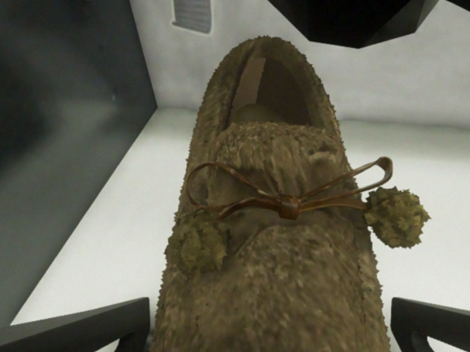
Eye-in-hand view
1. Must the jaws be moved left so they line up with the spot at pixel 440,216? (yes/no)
No.
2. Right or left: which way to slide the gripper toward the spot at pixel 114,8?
left
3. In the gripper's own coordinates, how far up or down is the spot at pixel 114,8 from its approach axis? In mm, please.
168 up
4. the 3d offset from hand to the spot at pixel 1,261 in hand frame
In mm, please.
124 left, 16 up and 15 forward
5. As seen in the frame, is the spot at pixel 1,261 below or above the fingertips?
Above.
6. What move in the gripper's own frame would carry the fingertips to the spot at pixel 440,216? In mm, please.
117 right, 25 up and 70 forward
